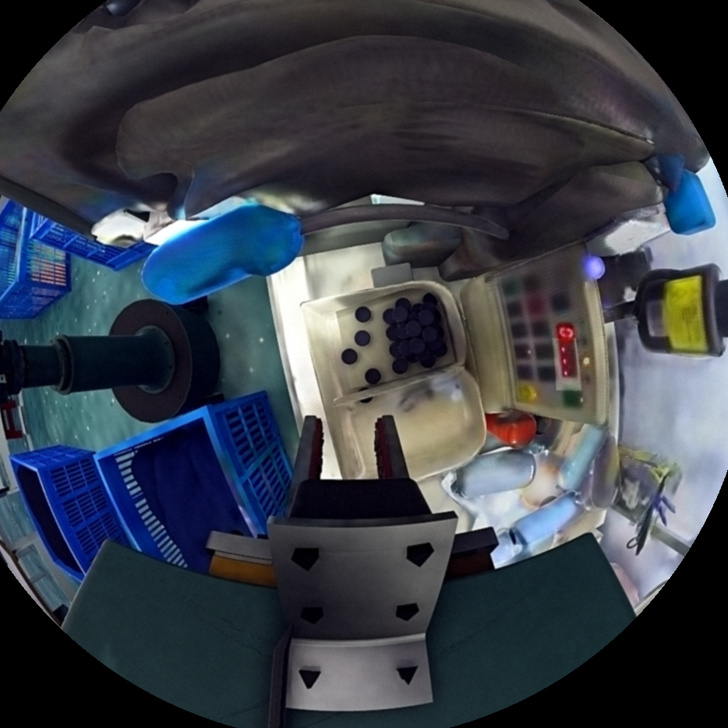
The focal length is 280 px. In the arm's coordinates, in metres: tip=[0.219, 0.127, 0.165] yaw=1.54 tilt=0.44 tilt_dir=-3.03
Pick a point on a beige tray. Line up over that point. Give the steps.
Beige tray: at (450, 413)
Where the gripper would land: (355, 387)
Offset right in the image ≈ 0.094 m
Offset up in the image ≈ -0.027 m
Image right, in the arm's axes = (cos(yaw), sin(yaw)) = (cos(1.54), sin(1.54)) = (0.031, 1.000)
Image up, in the arm's axes = (-sin(yaw), cos(yaw)) = (-1.000, 0.031)
Move = offset right · image right + offset up · image up = 0.094 · (0.031, 1.000) + (-0.027) · (-1.000, 0.031) = (0.030, 0.093) m
New position = tip + move = (0.219, 0.127) + (0.030, 0.093) = (0.249, 0.220) m
Length of the move = √(0.030² + 0.093²) = 0.098 m
Lined up to begin with (within 0.02 m)? 0.098 ≥ 0.02, so no
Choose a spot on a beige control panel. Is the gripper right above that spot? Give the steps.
Beige control panel: at (540, 318)
Where the gripper would land: (355, 387)
Offset right in the image ≈ 0.121 m
Offset up in the image ≈ 0.057 m
Image right, in the arm's axes = (cos(yaw), sin(yaw)) = (cos(1.54), sin(1.54)) = (0.031, 1.000)
Image up, in the arm's axes = (-sin(yaw), cos(yaw)) = (-1.000, 0.031)
Move = offset right · image right + offset up · image up = 0.121 · (0.031, 1.000) + 0.057 · (-1.000, 0.031) = (-0.053, 0.123) m
New position = tip + move = (0.219, 0.127) + (-0.053, 0.123) = (0.166, 0.250) m
Length of the move = √((-0.053)² + 0.123²) = 0.134 m
Lined up (within 0.02 m)? 0.134 ≥ 0.02, so no
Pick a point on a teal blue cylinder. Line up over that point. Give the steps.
Teal blue cylinder: at (566, 478)
Where the gripper would land: (355, 387)
Offset right in the image ≈ 0.320 m
Offset up in the image ≈ -0.165 m
Image right, in the arm's axes = (cos(yaw), sin(yaw)) = (cos(1.54), sin(1.54)) = (0.031, 1.000)
Image up, in the arm's axes = (-sin(yaw), cos(yaw)) = (-1.000, 0.031)
Move = offset right · image right + offset up · image up = 0.320 · (0.031, 1.000) + (-0.165) · (-1.000, 0.031) = (0.175, 0.315) m
New position = tip + move = (0.219, 0.127) + (0.175, 0.315) = (0.394, 0.442) m
Length of the move = √(0.175² + 0.315²) = 0.360 m
Lined up to begin with (within 0.02 m)? 0.360 ≥ 0.02, so no
